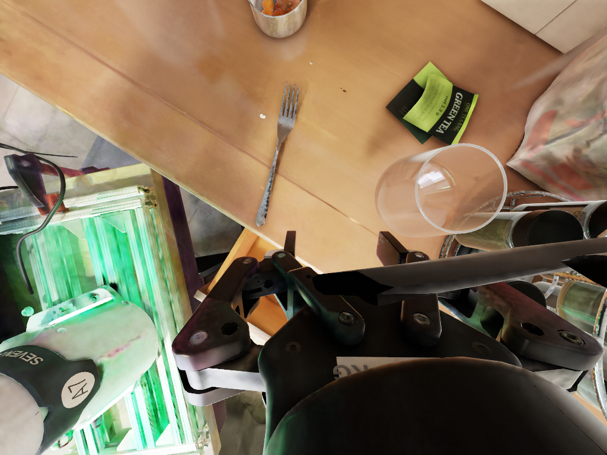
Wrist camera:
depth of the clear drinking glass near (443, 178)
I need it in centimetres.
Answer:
The depth is 24.3 centimetres.
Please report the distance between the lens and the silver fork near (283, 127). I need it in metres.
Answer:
I'd say 0.271 metres.
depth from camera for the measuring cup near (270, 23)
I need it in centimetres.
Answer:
Roughly 24.5 centimetres.
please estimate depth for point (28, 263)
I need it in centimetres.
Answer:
40.8 centimetres from the camera.
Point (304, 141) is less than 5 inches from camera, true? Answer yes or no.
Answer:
no
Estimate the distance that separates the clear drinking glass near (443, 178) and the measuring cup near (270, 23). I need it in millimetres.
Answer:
About 273 millimetres apart.
